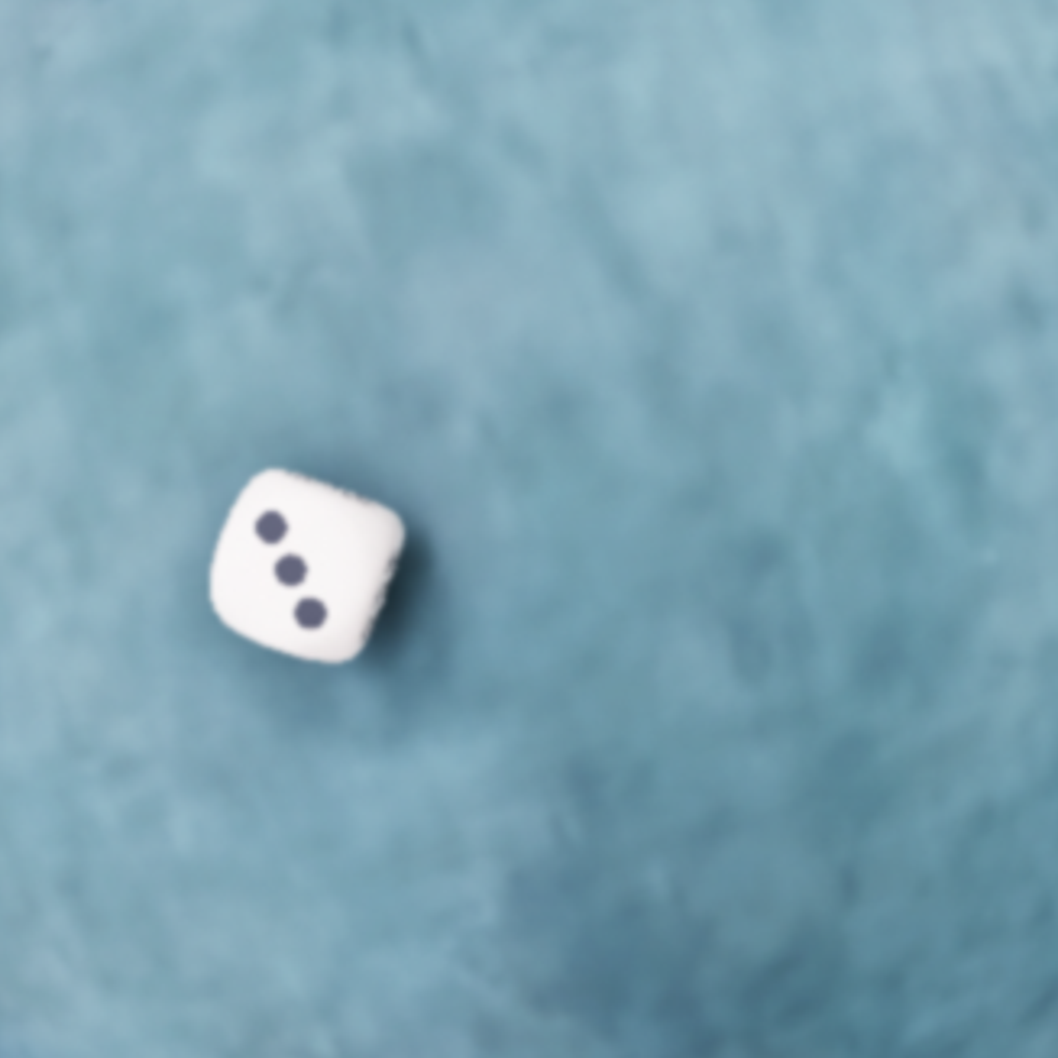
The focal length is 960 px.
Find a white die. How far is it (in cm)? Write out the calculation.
Location: (315, 600)
Opposite edges: (272, 646), (333, 486)
Size in pixels = sqrt((333 - 272)^2 + (646 - 486)^2) = 171 px
Actual size ≈ 1.8 cm
Depth = focal length * actual size / size in pixels = 960 * 1.8 / 171 = 10.1 cm
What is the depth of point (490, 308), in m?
0.114
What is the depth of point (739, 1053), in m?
0.123
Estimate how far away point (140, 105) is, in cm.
11.1
